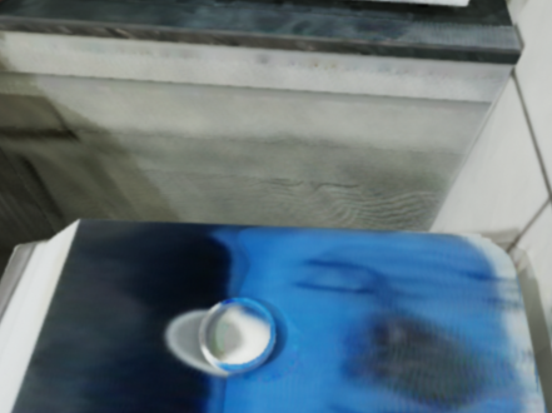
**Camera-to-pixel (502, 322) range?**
Depth: 40.1 cm.

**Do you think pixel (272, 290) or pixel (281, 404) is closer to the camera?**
Pixel (281, 404) sits closer.

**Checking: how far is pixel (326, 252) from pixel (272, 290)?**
Roughly 6.6 cm in a straight line.

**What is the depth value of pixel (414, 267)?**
Roughly 42.9 cm.

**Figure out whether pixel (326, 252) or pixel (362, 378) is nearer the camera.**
That would be pixel (362, 378).

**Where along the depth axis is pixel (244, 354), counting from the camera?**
Roughly 38.2 cm.

